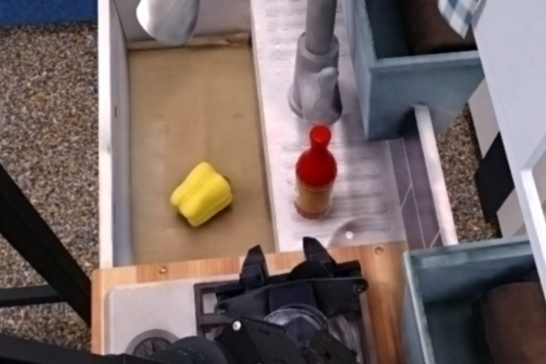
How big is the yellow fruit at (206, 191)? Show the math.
Physical size ≈ 5.5 cm
Edge pixels: (183, 215), (222, 176)
Size in the image = sqrt((222 - 183)^2 + (215 - 176)^2) = 55 px
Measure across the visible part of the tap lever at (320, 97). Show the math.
Physical size ≈ 3.5 cm
Edge pixels: (301, 99), (340, 95)
Size in the image = sqrt((340 - 301)^2 + (99 - 95)^2) = 39 px
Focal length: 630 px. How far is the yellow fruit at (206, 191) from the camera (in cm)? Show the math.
Depth = focal length * physical size / size in the image = 630 * 5.5 / 55 = 63.0 cm
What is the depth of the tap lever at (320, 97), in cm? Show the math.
Depth = focal length * physical size / size in the image = 630 * 3.5 / 39 = 56.5 cm
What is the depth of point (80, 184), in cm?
116.2
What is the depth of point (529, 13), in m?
0.29
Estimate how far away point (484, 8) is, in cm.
34.4
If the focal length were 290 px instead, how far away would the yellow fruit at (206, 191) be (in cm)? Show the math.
Depth = focal length * physical size / size in the image = 290 * 5.5 / 55 = 29.0 cm
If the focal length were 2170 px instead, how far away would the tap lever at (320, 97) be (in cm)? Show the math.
Depth = focal length * physical size / size in the image = 2170 * 3.5 / 39 = 194.7 cm
